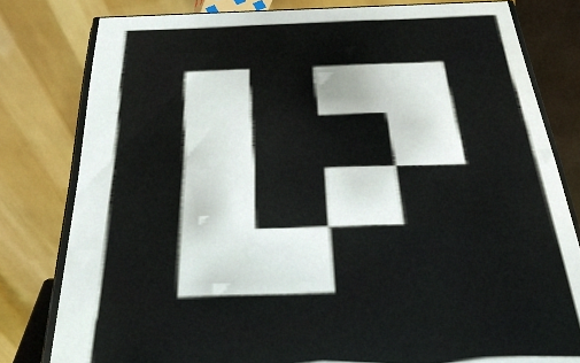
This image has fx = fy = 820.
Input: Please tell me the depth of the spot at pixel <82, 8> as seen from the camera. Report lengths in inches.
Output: 16.3 inches.
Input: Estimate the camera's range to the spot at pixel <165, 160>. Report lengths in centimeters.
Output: Roughly 9.5 centimeters from the viewpoint.
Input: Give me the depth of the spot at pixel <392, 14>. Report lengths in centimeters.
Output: 10.9 centimeters, roughly.
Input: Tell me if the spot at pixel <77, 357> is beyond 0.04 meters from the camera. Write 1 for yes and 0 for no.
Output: 1
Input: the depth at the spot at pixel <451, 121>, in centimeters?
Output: About 9.8 centimeters.
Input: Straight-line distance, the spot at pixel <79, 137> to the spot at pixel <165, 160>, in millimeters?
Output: Estimated: 11 millimeters.
